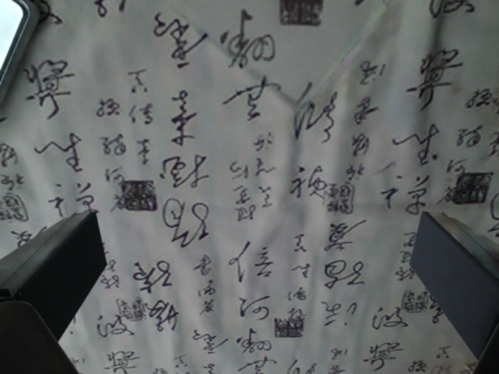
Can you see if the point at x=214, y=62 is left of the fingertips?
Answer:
Yes
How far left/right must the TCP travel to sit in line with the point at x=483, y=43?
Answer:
That's 17.6 cm right.
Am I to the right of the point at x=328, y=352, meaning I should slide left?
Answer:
No
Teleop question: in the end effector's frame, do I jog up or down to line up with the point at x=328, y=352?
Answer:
Go down.
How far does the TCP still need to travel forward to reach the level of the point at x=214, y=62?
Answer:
Roughly 16.7 cm.
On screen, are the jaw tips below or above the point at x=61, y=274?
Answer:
In the photo, the jaw tips are above the point at x=61, y=274.
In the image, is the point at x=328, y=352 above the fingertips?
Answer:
No.
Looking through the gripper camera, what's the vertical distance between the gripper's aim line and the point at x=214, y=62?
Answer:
You need 4.0 cm up.
